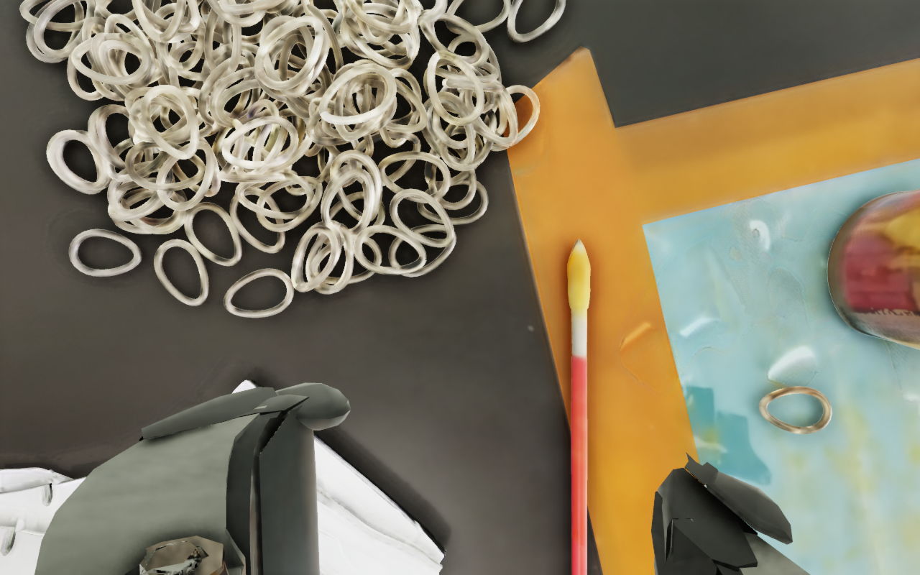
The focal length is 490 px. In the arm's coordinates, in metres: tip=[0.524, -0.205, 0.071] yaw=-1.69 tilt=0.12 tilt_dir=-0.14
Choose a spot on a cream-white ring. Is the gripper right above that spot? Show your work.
Cream-white ring: at (241, 163)
Going straight down, the gripper lands at: (474, 390)
Gap right in the picture ≈ -0.091 m
Gap up in the picture ≈ 0.093 m
Picture right, in the arm's axes = (cos(yaw), sin(yaw)) = (cos(-1.69), sin(-1.69)) = (-0.119, -0.993)
Picture up, in the arm's axes = (-sin(yaw), cos(yaw)) = (0.993, -0.119)
Move = gap right × picture right + gap up × picture up = -0.091 × (-0.119, -0.993) + 0.093 × (0.993, -0.119) = (0.103, 0.079) m
New position = tip + move = (0.524, -0.205) + (0.103, 0.079) = (0.627, -0.126) m
Length of the move = √(0.103² + 0.079²) = 0.130 m
Lined up (within 0.02 m)? 0.130 ≥ 0.02, so no
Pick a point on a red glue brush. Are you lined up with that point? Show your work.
Red glue brush: at (581, 297)
Going straight down, the gripper lands at: (474, 390)
Gap right in the picture ≈ 0.045 m
Gap up in the picture ≈ 0.040 m
Picture right, in the arm's axes = (cos(yaw), sin(yaw)) = (cos(-1.69), sin(-1.69)) = (-0.119, -0.993)
Picture up, in the arm's axes = (-sin(yaw), cos(yaw)) = (0.993, -0.119)
Move = gap right × picture right + gap up × picture up = 0.045 × (-0.119, -0.993) + 0.040 × (0.993, -0.119) = (0.034, -0.049) m
New position = tip + move = (0.524, -0.205) + (0.034, -0.049) = (0.558, -0.254) m
Length of the move = √(0.034² + (-0.049)²) = 0.060 m
Lined up (within 0.02 m)? 0.060 ≥ 0.02, so no
